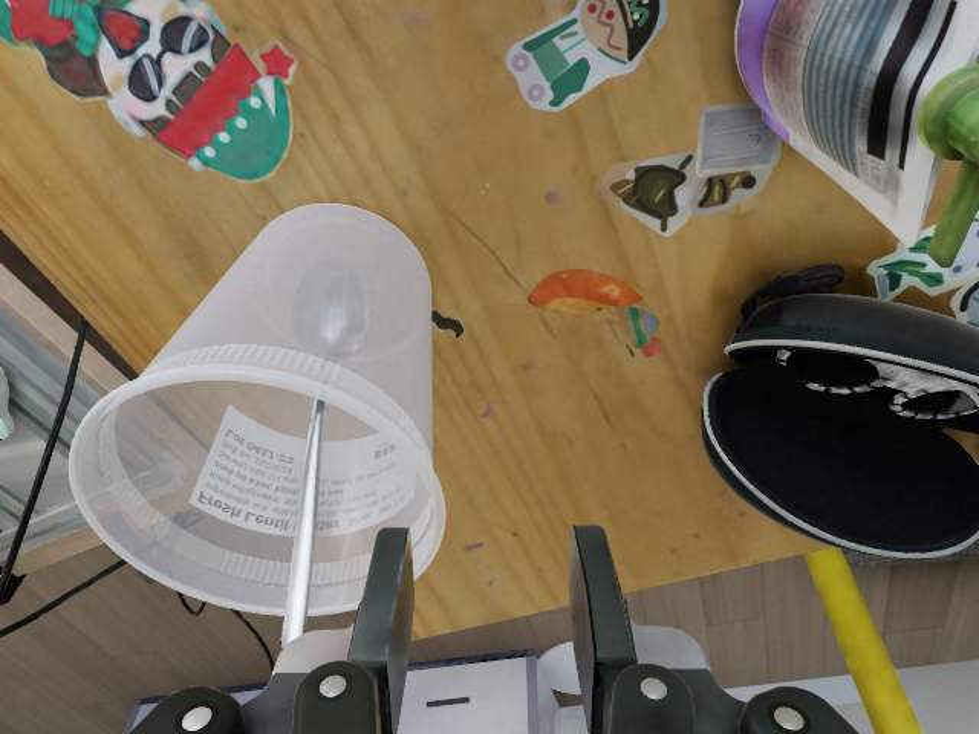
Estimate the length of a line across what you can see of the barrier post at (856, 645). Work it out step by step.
Actual size ≈ 6.4 cm
Edges: (842, 652), (880, 636)
Size in the image = √((880 - 842)² + (652 - 636)²) = 41 px
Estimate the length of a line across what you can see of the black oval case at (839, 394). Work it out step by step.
Actual size ≈ 13.0 cm
Edges: (839, 264), (839, 548)
Size in the image = 548 - 264 = 284 px
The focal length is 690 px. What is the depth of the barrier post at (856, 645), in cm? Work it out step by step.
Distance from the camera = focal length × actual size / size in the image = 690 × 6.4 / 41 = 107.7 cm
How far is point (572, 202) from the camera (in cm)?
30.2
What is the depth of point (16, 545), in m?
0.405
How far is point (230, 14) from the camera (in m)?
0.257
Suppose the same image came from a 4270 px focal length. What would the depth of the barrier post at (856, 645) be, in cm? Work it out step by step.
Distance from the camera = focal length × actual size / size in the image = 4270 × 6.4 / 41 = 666.5 cm
